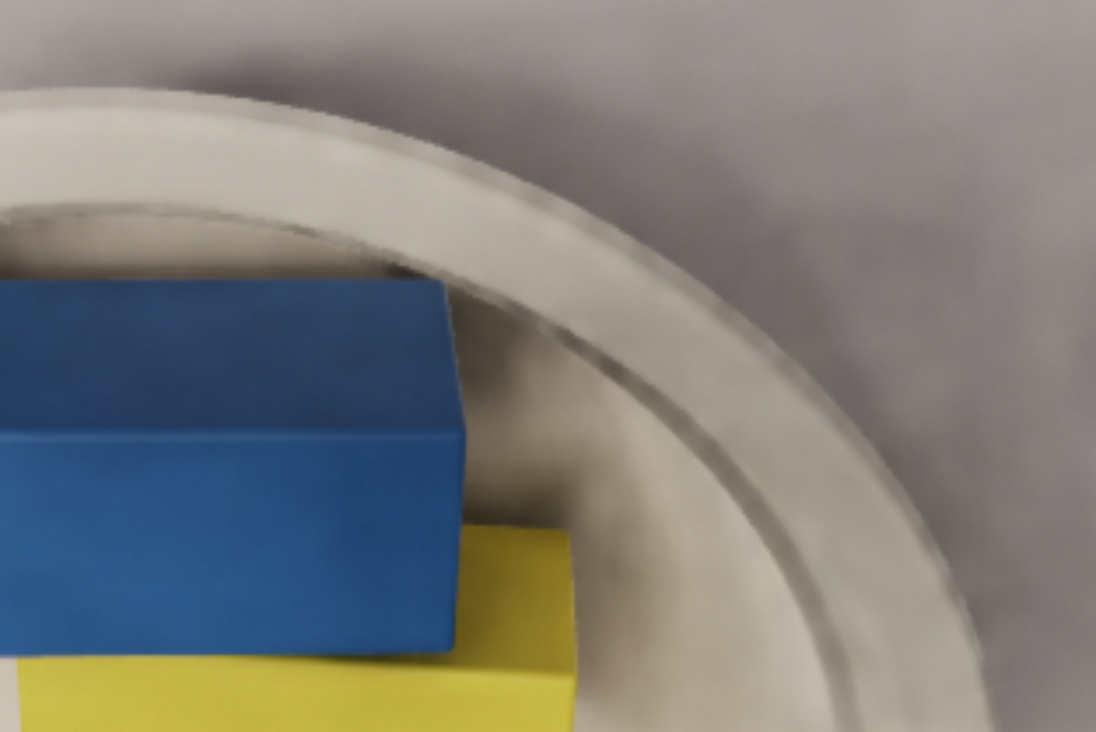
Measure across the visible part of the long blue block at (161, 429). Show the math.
Physical size: about 3.9 cm
Edge pixels: (161, 281), (161, 654)
Size in pixels = 654 - 281 = 373 px
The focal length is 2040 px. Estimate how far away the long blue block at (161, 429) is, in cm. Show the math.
Distance = focal length * physical size / size in pixels = 2040 * 3.9 / 373 = 21.3 cm
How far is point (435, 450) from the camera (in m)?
0.195
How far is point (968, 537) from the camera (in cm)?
23.8
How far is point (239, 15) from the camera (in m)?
0.210
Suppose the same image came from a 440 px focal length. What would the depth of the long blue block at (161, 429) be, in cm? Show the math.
Distance = focal length * physical size / size in pixels = 440 * 3.9 / 373 = 4.6 cm
